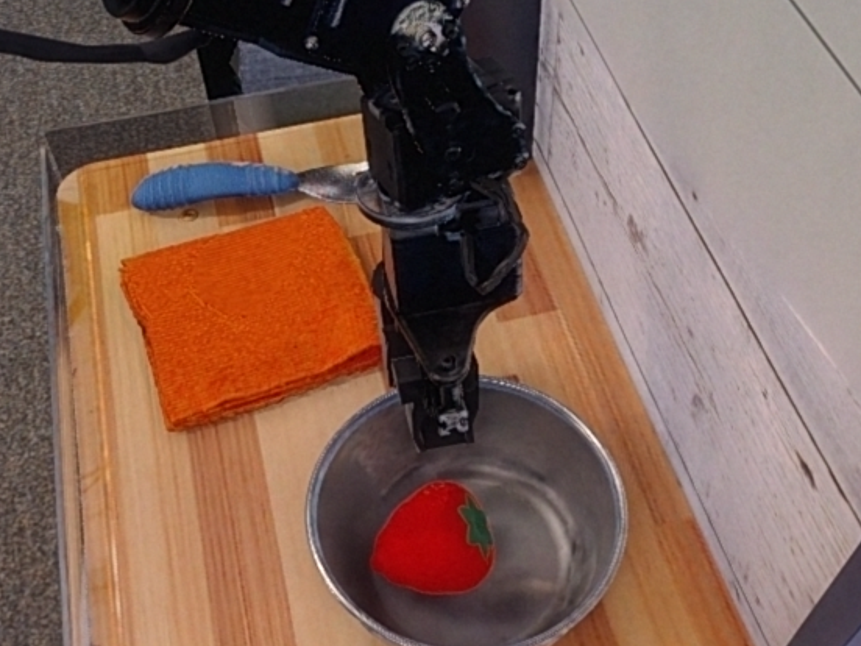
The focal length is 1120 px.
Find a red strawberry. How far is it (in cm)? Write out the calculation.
Pixel: (429, 537)
Endpoints: (393, 511), (487, 574)
Size in pixels = sqrt((487 - 393)**2 + (574 - 511)**2) = 113 px
True size ~ 4.2 cm
Distance = focal length * true size / size in pixels = 1120 * 4.2 / 113 = 41.6 cm
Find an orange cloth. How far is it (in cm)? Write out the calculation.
Pixel: (309, 322)
Endpoints: (146, 348), (368, 278)
Size in pixels = sqrt((368 - 146)**2 + (348 - 278)**2) = 233 px
True size ~ 10.6 cm
Distance = focal length * true size / size in pixels = 1120 * 10.6 / 233 = 51.0 cm
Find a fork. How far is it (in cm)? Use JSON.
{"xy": [240, 178], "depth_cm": 55.6}
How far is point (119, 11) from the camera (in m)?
0.285
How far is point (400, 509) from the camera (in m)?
0.419
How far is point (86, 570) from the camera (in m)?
0.444
